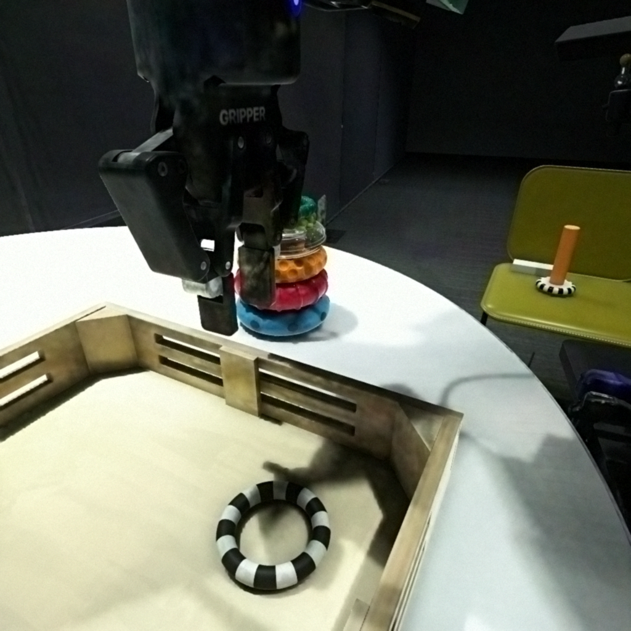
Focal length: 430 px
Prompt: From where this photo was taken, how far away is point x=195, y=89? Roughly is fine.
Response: 0.18 metres

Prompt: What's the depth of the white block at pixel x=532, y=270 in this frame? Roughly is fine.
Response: 1.40 metres

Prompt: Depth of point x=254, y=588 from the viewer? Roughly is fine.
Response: 0.21 metres

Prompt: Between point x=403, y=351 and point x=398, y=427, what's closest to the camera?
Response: point x=398, y=427

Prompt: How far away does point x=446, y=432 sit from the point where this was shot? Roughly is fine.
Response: 0.23 metres

